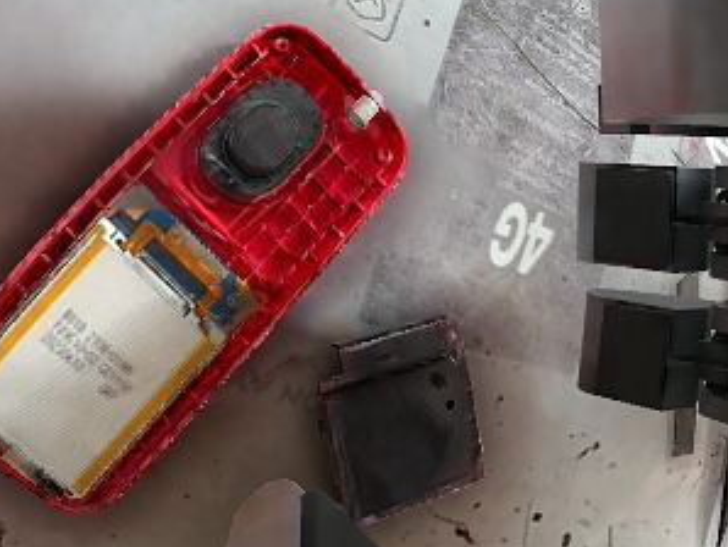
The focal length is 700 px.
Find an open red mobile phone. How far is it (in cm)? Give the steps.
Position in the image: (89, 326)
Opposite edges: (89, 188), (259, 341)
Apparent size = sqrt((259 - 89)**2 + (341 - 188)**2) = 229 px
True size ~ 4.7 cm
Distance = focal length * true size / apparent size = 700 * 4.7 / 229 = 14.4 cm
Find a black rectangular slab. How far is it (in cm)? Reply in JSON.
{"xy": [379, 443], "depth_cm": 16.0}
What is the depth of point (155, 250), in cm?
13.9
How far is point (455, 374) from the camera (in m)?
0.166
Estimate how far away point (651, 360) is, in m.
0.135
